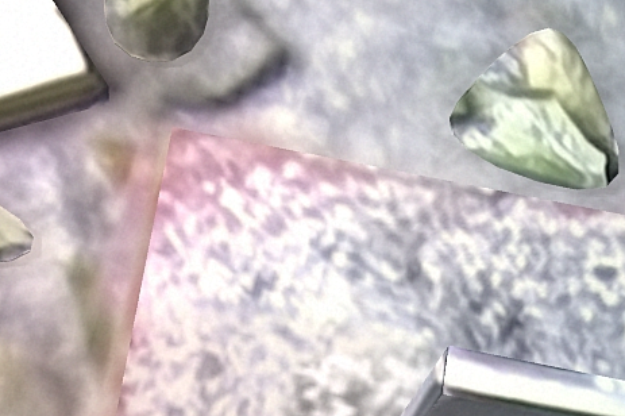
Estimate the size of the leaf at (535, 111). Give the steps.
True span ~ 6.1 cm
Opposite edges: (489, 66), (608, 184)
Span in the image = sqrt((608 - 489)**2 + (184 - 66)**2) = 168 px
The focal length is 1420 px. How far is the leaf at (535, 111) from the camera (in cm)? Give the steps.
Distance from the camera = focal length * true span / span in the image = 1420 * 6.1 / 168 = 51.6 cm
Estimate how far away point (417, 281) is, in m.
0.476
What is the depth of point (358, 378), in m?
0.459
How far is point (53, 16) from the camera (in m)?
0.499
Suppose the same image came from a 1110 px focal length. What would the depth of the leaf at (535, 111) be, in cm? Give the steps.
Distance from the camera = focal length * true span / span in the image = 1110 * 6.1 / 168 = 40.3 cm
